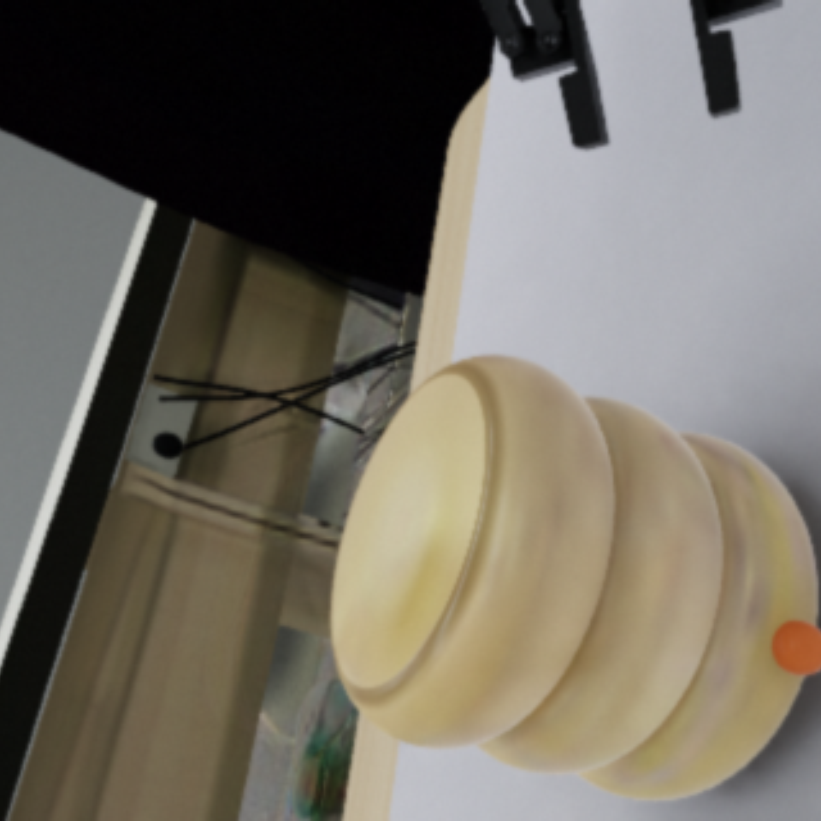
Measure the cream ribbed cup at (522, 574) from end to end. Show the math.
Physical size ~ 12.5 cm
Edges: (351, 504), (799, 687)
Size in pixels = sqrt((799 - 351)**2 + (687 - 504)**2) = 484 px
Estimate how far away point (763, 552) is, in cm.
23.8
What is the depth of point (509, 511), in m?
0.215
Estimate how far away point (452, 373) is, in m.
0.259
